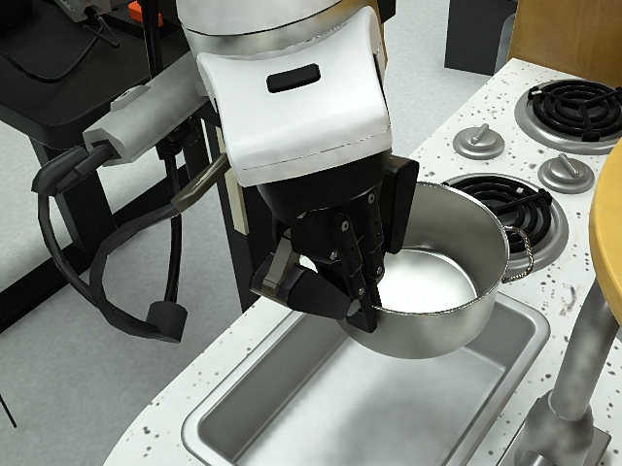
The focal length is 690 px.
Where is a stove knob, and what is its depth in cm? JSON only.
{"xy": [569, 175], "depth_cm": 65.2}
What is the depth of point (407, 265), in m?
0.538
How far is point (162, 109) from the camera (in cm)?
35.2
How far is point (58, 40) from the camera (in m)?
0.654
